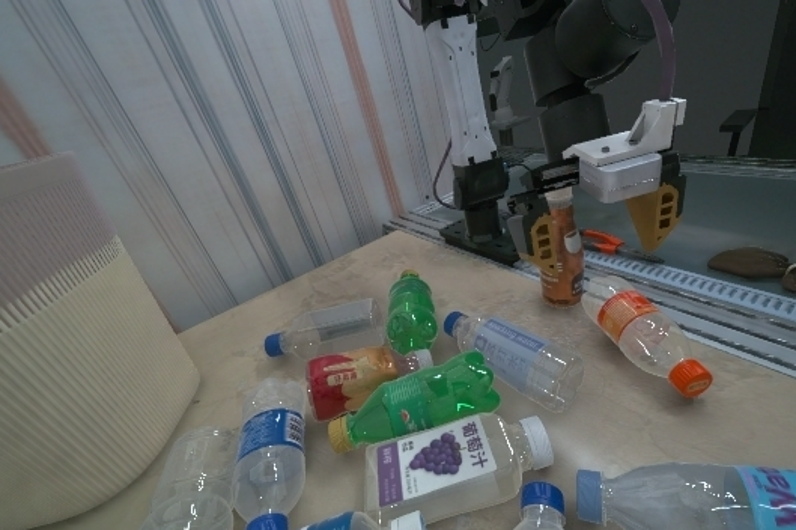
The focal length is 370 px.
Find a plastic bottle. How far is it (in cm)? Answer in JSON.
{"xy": [396, 481], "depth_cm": 28.6}
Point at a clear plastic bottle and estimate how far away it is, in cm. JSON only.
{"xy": [629, 309], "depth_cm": 38.2}
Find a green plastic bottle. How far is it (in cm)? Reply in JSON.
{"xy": [449, 395], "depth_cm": 33.3}
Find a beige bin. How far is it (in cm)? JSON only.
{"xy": [89, 353], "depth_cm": 34.4}
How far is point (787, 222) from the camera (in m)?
0.568
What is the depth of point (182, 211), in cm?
64.3
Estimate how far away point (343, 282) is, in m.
0.672
